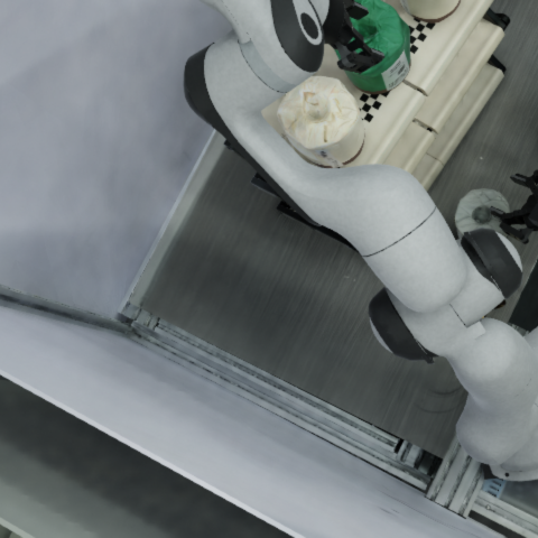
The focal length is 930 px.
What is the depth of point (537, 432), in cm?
170.5
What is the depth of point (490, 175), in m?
1.918
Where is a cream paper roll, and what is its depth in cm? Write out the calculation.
Location: (323, 119)
Endpoints: (293, 145), (356, 101)
Size in the image = √((356 - 293)² + (145 - 101)²) = 77 px
Actual size ≈ 11.7 cm
Depth = focal length × actual size / size in the image = 930 × 11.7 / 77 = 141.3 cm
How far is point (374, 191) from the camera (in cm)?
108.7
